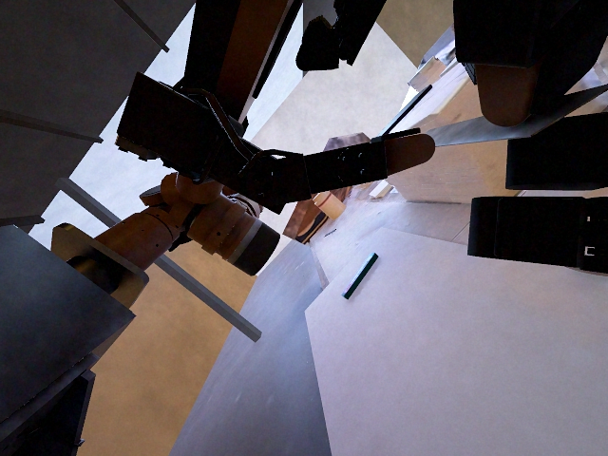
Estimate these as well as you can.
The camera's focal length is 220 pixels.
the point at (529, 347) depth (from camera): 18 centimeters.
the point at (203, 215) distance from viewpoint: 29 centimeters.
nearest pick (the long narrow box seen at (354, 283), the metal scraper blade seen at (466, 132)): The metal scraper blade.
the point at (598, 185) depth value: 8 centimeters.
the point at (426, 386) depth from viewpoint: 22 centimeters.
